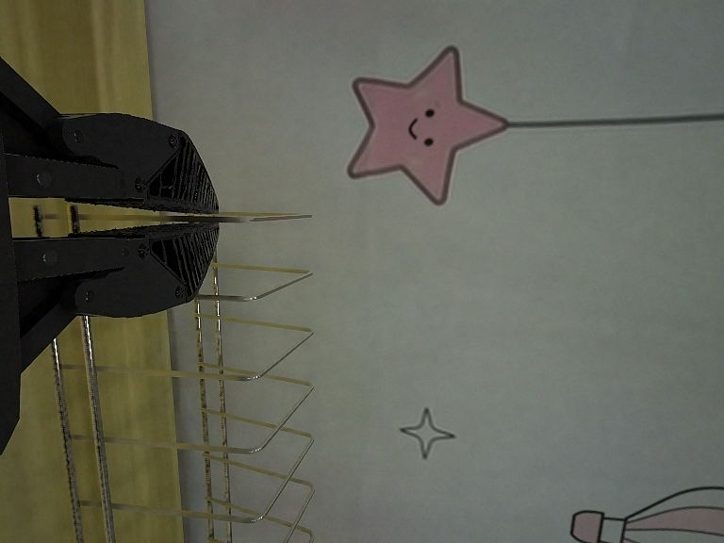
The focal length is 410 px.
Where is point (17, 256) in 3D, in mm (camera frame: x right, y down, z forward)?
(-70, -3, 83)

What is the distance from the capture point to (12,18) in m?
0.21

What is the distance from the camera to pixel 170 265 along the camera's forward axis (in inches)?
5.67

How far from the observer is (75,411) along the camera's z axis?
0.849 ft

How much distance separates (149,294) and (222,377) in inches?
2.75

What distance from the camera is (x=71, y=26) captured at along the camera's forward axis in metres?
0.24

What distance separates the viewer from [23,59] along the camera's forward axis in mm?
219

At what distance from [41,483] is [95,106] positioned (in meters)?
0.23

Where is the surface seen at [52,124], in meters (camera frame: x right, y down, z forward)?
(-0.071, -0.034, 0.094)

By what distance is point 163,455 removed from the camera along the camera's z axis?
13.15 inches

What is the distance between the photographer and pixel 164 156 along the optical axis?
13.3 centimetres

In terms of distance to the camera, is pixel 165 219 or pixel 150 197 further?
pixel 165 219

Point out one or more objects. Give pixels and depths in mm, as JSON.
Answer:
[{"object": "wire plate rack", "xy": [101, 447], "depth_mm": 195}]

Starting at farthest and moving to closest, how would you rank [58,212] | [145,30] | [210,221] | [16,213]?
[145,30] → [58,212] → [16,213] → [210,221]

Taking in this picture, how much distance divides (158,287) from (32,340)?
0.04 m

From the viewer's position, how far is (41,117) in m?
0.09

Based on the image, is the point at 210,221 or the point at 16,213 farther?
the point at 16,213
